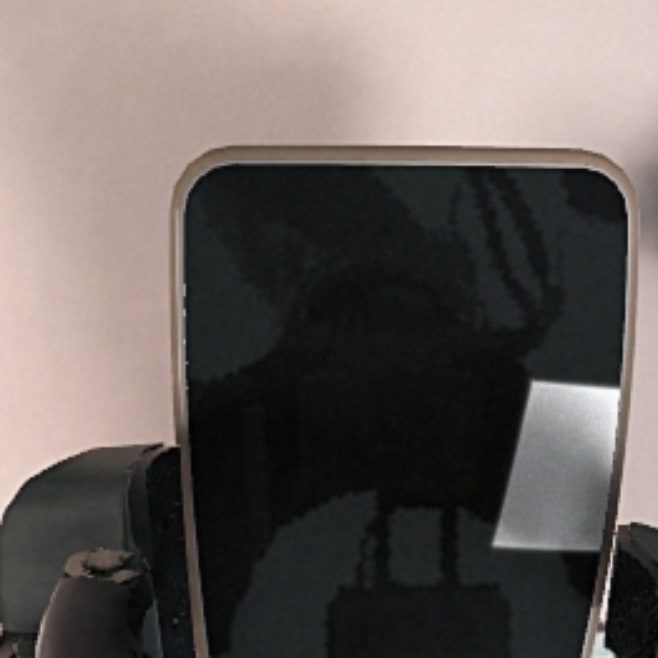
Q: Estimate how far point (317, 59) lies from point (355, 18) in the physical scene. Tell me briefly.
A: roughly 19 mm
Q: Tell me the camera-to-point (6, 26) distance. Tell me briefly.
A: 194 mm, roughly.
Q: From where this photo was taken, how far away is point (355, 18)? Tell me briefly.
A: Somewhere near 193 mm.
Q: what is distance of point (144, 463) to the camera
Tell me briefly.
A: It's roughly 85 mm from the lens.
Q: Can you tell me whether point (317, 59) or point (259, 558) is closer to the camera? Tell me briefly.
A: Going with point (259, 558).
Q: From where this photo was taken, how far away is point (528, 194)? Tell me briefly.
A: Point (528, 194) sits about 95 mm away.
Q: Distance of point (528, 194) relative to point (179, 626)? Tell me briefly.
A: It's about 90 mm.
